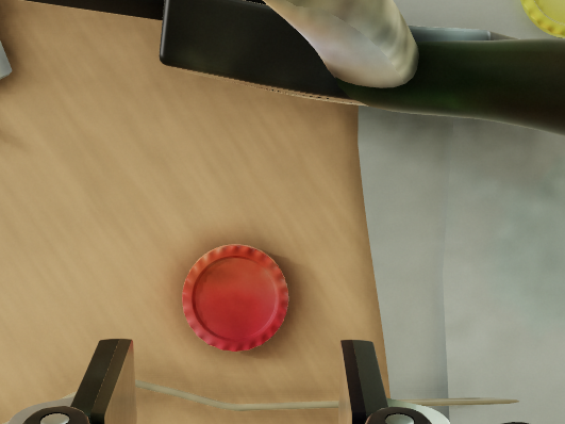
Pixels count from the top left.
Looking at this photo, what's the depth of the surface at (60,196)? Answer in cm. Leave out the unit. 27.3
What's the z-distance of the surface at (225,299) from the camera? Answer in cm. Leave out the unit. 27.0
whether the surface at (353,71) is farther from the viewer than the surface at (491,420)
(yes/no) no
I'd like to know the distance between the surface at (564,347) and the surface at (353,71). Answer in cm. Leave out the unit. 12.4
depth of the surface at (251,396)
Answer in cm. Leave out the unit. 27.7
The surface at (60,196) is how far from the surface at (491,420)? Answer in cm. Leave out the unit. 14.8
Report the depth value at the surface at (564,347). Answer in cm. Leave out the unit. 27.6
